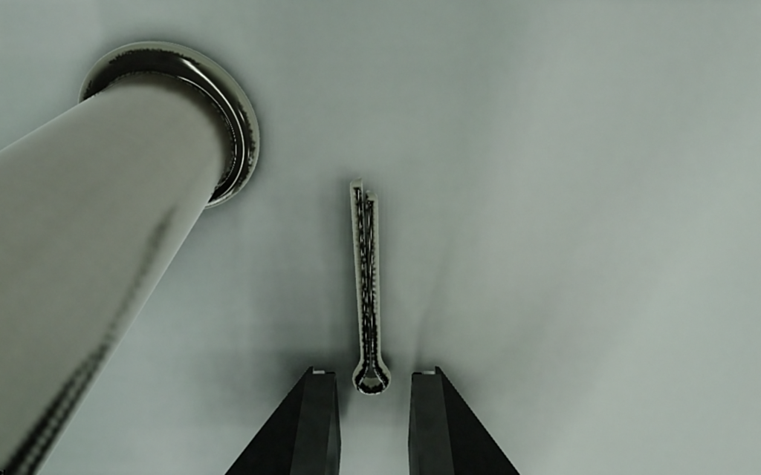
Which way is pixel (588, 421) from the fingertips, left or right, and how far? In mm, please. right 54 millimeters
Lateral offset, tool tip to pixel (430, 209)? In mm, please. right 10 millimeters
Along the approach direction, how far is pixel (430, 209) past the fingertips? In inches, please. 0.3 inches
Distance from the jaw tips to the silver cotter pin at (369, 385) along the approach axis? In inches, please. 0.2 inches
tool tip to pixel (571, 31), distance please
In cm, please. 8.5 centimeters
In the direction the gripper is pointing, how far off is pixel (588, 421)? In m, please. 0.008 meters
